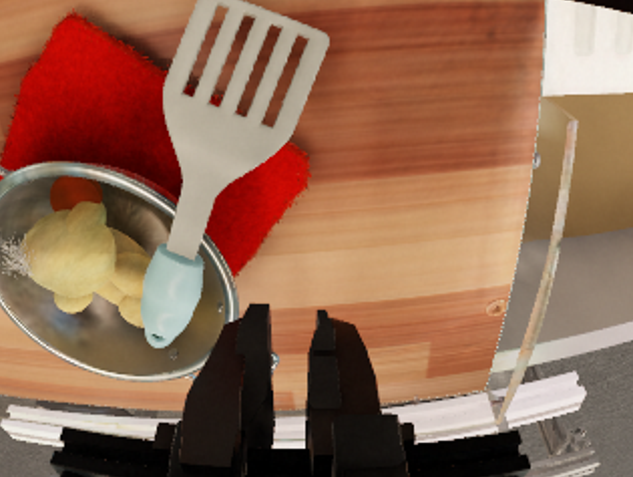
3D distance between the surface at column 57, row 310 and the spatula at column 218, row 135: 117mm.
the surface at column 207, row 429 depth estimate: 81mm.
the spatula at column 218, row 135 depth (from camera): 108mm.
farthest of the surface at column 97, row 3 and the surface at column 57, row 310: The surface at column 57, row 310.
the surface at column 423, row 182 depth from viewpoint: 164mm.
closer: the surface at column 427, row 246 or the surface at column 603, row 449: The surface at column 427, row 246.
